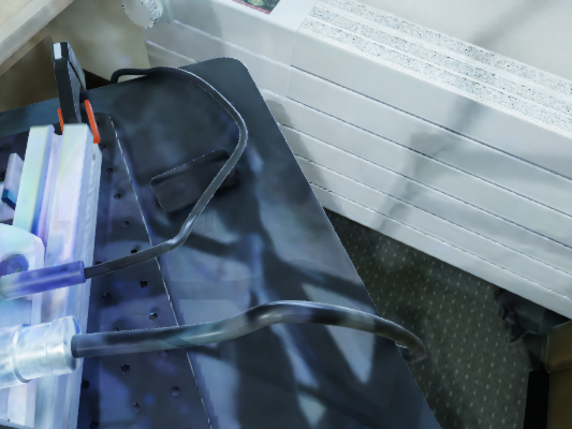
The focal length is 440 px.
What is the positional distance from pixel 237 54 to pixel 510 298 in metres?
0.87

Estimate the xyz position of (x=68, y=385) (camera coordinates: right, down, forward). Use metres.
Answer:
(-0.130, 0.102, 0.256)

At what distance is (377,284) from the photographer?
112.9 cm

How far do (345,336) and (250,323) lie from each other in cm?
11.9

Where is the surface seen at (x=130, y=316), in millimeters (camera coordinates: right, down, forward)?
(-105, 69, 293)

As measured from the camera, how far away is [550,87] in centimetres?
64.9

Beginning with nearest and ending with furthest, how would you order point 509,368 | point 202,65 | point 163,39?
point 202,65 → point 163,39 → point 509,368

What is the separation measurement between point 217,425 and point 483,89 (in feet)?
1.89

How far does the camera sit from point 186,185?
1.160 ft

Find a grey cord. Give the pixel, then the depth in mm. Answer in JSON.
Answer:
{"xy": [184, 231], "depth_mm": 279}

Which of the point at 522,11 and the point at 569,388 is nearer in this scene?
the point at 522,11

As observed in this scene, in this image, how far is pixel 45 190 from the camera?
299 millimetres

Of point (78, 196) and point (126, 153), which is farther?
point (126, 153)

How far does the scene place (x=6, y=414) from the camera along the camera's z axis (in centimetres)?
20.5

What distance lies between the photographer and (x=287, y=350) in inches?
11.93

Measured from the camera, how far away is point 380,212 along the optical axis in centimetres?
93.8

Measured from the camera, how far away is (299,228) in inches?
13.71

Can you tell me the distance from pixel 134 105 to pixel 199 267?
0.17 metres
